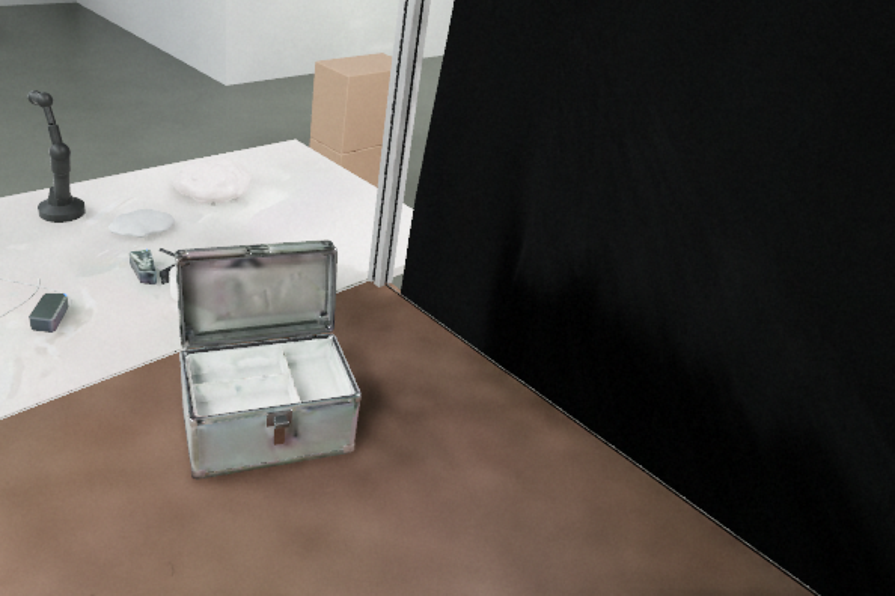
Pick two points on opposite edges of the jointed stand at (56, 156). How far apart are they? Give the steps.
Physical size ≈ 27.8 cm
Endpoints: (51, 96), (62, 222)
Size in the image = √((62 − 51)² + (222 − 96)²) = 126 px
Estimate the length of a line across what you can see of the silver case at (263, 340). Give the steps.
Physical size ≈ 33.1 cm
Endpoints: (250, 245), (280, 464)
Size in the image = √((280 − 250)² + (464 − 245)²) = 221 px
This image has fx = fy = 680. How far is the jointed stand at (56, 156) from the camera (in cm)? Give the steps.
Distance = focal length × physical size ÷ size in the image = 680 × 27.8 ÷ 126 = 150.0 cm
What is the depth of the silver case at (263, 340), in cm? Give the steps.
Distance = focal length × physical size ÷ size in the image = 680 × 33.1 ÷ 221 = 101.8 cm
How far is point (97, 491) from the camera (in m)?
0.95
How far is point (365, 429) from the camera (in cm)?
110.9
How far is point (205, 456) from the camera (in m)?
0.97
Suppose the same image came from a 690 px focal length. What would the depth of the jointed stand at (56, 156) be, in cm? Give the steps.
Distance = focal length × physical size ÷ size in the image = 690 × 27.8 ÷ 126 = 152.2 cm
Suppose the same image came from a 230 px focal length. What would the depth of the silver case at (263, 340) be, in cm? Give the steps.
Distance = focal length × physical size ÷ size in the image = 230 × 33.1 ÷ 221 = 34.4 cm
